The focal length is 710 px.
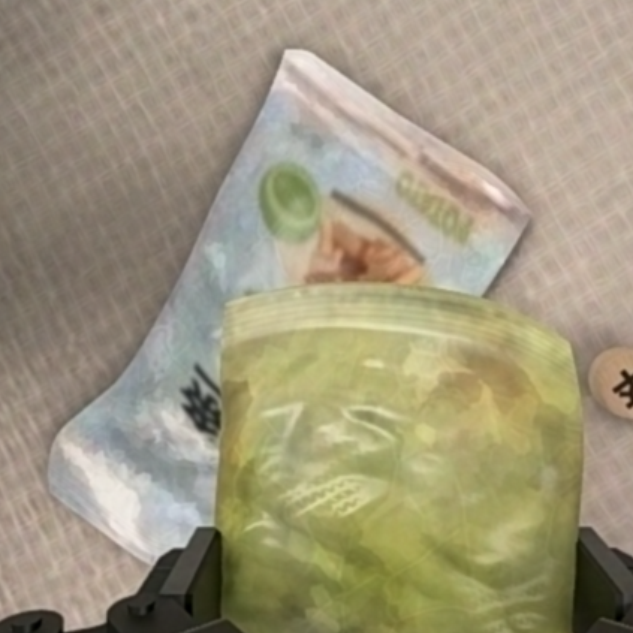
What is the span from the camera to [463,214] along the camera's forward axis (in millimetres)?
267

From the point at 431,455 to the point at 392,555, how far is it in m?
0.023

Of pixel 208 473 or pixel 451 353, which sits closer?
pixel 451 353

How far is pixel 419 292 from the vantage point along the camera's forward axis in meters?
0.171

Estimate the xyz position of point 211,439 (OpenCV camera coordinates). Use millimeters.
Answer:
(-39, 45, 276)

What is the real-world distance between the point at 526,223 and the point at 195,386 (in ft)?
0.457

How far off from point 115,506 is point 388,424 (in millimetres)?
168

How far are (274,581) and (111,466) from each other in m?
0.142

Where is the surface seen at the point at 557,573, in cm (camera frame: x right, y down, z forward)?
(5.4, 5.7, 16.4)

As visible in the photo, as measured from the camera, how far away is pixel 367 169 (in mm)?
270

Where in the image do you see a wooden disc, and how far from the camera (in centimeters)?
(632, 398), 25.5 centimeters

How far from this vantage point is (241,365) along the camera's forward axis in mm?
178

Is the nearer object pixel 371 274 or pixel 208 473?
pixel 371 274

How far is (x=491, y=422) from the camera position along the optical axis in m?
0.163

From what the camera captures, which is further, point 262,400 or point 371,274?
point 371,274

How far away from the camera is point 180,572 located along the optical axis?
0.155m

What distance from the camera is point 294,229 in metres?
0.266

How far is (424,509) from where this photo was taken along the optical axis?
0.162 metres
